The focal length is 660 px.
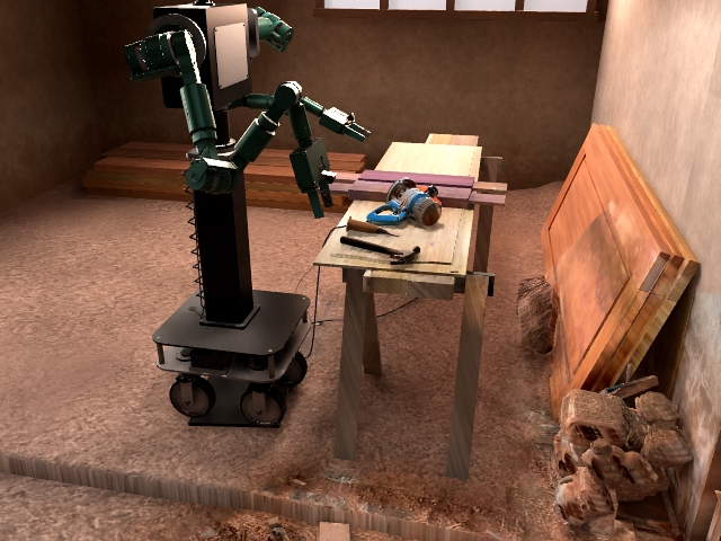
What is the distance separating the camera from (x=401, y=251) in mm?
2124

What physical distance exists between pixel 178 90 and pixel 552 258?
234.9cm

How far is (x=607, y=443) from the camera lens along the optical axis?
1.88 metres

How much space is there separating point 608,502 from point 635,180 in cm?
148.5

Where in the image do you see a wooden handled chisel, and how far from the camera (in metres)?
(366,229), 2.325 metres

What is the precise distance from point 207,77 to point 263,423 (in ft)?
4.05

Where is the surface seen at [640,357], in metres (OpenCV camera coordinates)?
(0.936, 0.292, 2.205)

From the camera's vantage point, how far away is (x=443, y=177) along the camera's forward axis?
2.83 meters

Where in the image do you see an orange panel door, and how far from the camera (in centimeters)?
(579, 244), 314.6 centimeters

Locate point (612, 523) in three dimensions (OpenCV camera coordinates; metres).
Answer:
(0.745, 0.748, 1.951)

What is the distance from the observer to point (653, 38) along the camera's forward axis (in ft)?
9.76

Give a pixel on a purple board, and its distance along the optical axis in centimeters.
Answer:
[462, 194], 261.9 centimeters

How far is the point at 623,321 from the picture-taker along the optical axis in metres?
2.23

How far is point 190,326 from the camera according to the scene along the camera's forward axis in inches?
93.58

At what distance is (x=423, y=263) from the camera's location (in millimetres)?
2124

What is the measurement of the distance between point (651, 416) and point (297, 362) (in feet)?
4.21

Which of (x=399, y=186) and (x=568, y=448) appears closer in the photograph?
(x=568, y=448)

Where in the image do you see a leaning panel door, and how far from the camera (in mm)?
(604, 377), 2300 mm

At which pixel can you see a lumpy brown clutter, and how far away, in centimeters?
(625, 469), 185.8 centimeters

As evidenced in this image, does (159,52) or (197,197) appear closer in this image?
(159,52)

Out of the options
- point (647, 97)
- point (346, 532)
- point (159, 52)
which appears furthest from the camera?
point (647, 97)

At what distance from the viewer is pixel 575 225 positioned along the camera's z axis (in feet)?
11.06
